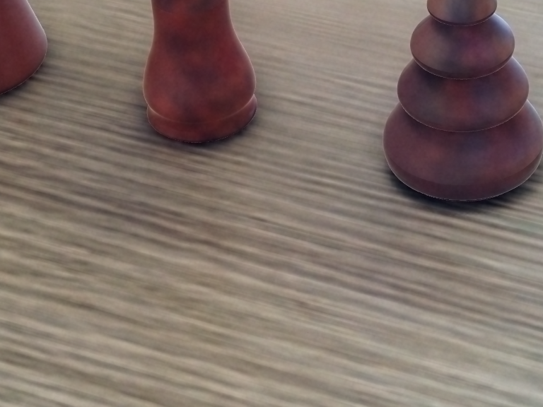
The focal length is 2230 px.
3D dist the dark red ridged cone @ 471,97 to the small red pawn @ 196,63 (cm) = 6
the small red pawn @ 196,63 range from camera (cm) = 48
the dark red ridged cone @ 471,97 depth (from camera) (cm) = 46
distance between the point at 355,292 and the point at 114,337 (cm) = 5
